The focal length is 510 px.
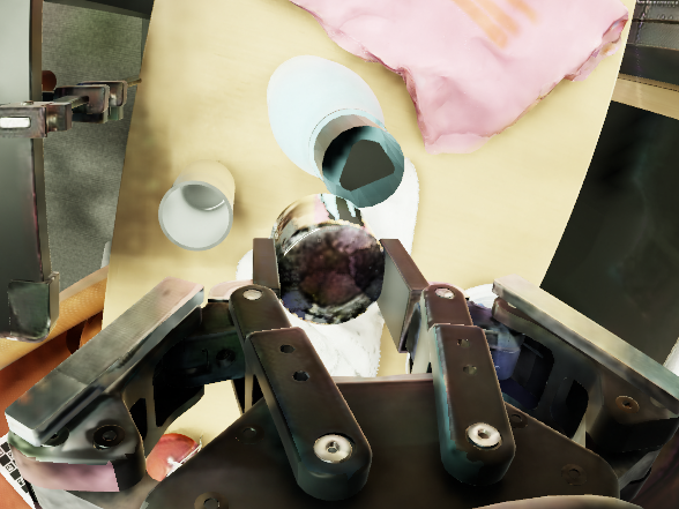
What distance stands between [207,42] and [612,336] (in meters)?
0.391

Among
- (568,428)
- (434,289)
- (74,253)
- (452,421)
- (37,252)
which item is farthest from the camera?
(74,253)

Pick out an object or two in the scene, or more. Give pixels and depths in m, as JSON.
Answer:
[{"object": "bottle", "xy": [318, 131], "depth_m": 0.211}, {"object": "cup", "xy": [207, 206], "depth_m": 0.451}, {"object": "pink cloth", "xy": [456, 4], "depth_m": 0.377}]

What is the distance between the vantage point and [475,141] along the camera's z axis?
46.4 cm

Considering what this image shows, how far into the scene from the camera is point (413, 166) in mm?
459

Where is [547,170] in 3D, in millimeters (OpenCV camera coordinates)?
(217, -83, 490)

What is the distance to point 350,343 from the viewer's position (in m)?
0.448

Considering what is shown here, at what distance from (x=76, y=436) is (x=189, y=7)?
15.71 inches

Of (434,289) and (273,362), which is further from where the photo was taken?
(434,289)

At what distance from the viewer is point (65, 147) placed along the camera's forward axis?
1098 millimetres

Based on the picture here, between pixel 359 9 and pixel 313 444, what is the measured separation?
15.11 inches

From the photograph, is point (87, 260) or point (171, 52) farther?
point (87, 260)

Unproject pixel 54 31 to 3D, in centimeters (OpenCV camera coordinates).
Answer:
(-65.7, -53.4, 97.8)

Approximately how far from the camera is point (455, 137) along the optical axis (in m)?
0.459

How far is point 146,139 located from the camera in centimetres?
42.1

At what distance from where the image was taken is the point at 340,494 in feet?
0.231

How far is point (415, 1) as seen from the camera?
0.378 m

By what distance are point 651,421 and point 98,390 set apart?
4.25 inches
